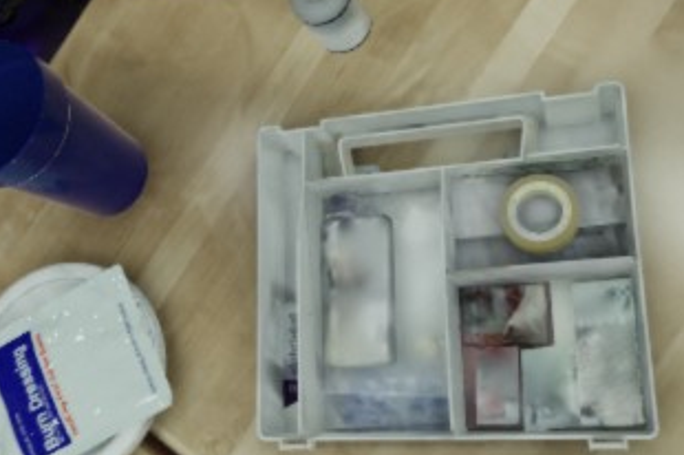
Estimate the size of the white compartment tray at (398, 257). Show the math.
Real size ≈ 23.1 cm
Edge pixels: (258, 302), (641, 263)
Size in the image = √((641 − 258)² + (302 − 263)²) = 385 px
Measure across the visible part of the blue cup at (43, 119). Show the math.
Real size ≈ 7.9 cm
Edge pixels: (18, 191), (59, 77)
Size in the image = √((59 − 18)² + (191 − 77)²) = 121 px
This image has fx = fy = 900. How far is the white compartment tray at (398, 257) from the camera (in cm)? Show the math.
Depth = focal length × real size ÷ size in the image = 900 × 23.1 ÷ 385 = 54.0 cm
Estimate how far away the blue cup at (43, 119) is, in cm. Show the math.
Depth = focal length × real size ÷ size in the image = 900 × 7.9 ÷ 121 = 58.8 cm
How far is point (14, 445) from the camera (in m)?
0.61
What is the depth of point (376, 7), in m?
0.63
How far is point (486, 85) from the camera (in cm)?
59.3
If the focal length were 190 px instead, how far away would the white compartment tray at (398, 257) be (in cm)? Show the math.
Depth = focal length × real size ÷ size in the image = 190 × 23.1 ÷ 385 = 11.4 cm
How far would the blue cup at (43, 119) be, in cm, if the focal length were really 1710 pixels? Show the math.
Depth = focal length × real size ÷ size in the image = 1710 × 7.9 ÷ 121 = 111.6 cm
